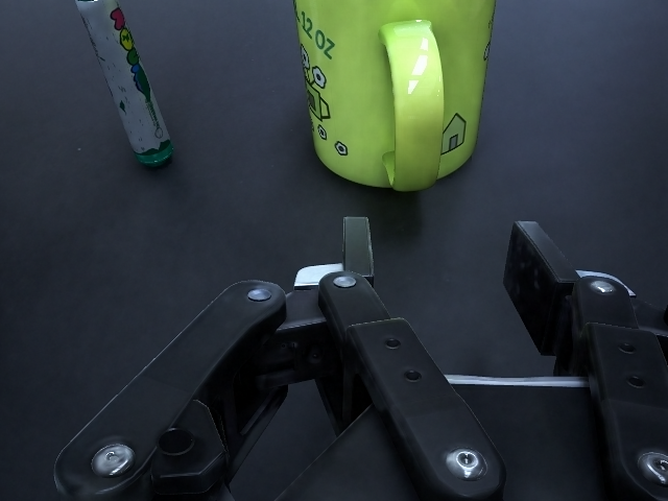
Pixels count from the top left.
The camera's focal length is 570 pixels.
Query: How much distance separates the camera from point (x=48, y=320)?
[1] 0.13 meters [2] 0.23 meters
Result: 2
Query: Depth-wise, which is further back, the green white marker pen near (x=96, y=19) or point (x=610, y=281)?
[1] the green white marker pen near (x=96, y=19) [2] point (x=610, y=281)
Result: 1
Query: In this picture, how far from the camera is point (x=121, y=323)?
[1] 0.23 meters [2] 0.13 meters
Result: 1
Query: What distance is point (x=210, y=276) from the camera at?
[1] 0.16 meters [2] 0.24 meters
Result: 2
